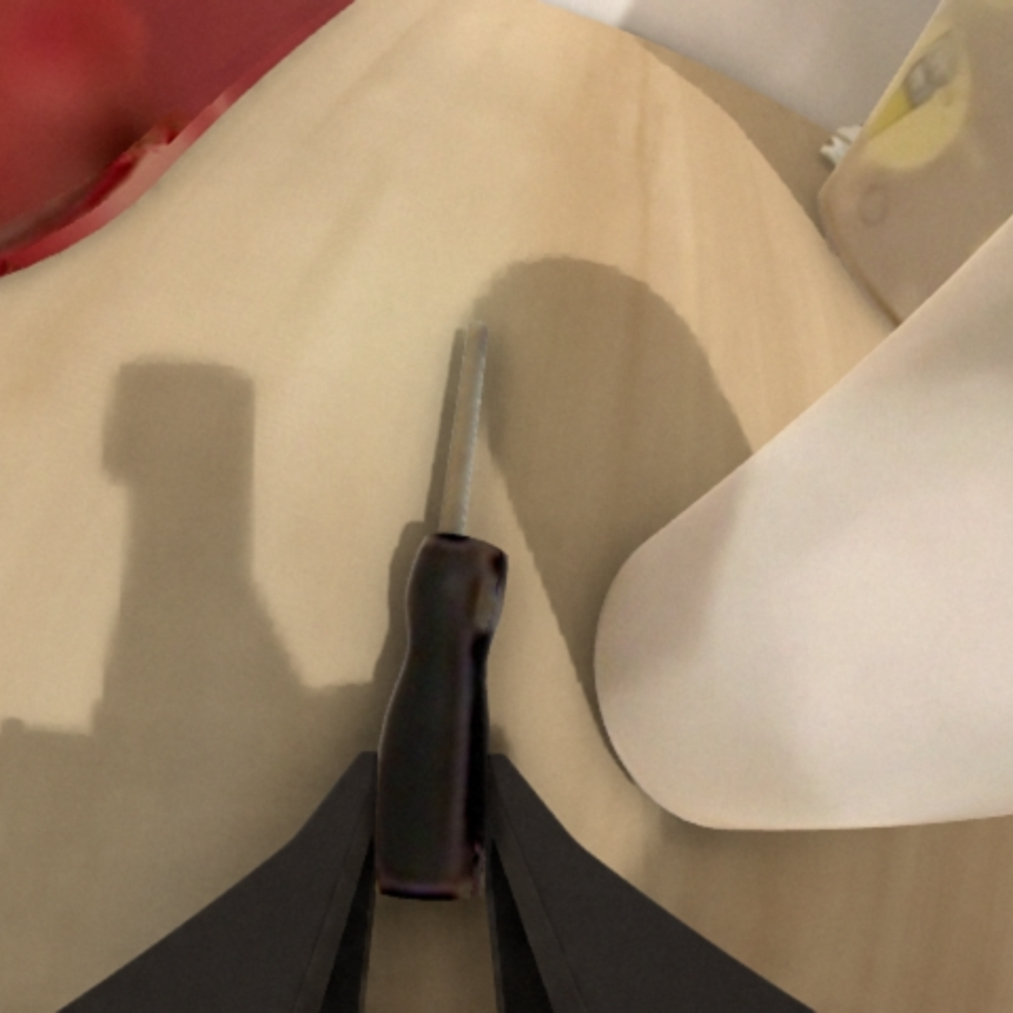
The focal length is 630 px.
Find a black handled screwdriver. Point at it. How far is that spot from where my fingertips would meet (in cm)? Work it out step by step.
Where the fingertips would meet: pixel (431, 778), depth ≈ 10.4 cm
Black handled screwdriver: pixel (437, 735), depth ≈ 9.7 cm
Forward = object depth − fingertip depth = 9.7 − 10.4 = -0.7 cm
Right of the fingertips ≈ 0.1 cm
Down from the fingertips ≈ -1.1 cm
Total distance = √(forward² + right² + down²) = √((-0.7)² + 0.1² + (-1.1)²) = 1.3 cm
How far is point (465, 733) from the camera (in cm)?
9.9
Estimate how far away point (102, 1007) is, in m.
0.033
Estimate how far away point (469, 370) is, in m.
0.141
